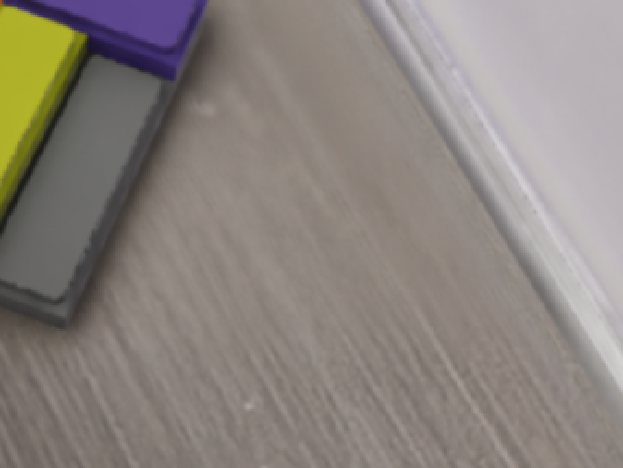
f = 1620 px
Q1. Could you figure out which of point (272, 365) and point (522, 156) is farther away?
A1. point (522, 156)

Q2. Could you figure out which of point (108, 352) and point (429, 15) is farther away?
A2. point (429, 15)

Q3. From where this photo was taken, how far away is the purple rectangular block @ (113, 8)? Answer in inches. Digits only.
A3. 21.4

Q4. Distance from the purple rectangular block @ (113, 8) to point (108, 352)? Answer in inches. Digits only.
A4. 4.7

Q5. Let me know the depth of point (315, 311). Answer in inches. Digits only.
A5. 20.9

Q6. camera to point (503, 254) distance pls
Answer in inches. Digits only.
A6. 21.7

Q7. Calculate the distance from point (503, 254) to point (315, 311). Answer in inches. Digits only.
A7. 2.8

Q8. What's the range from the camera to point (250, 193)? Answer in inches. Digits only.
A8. 21.6

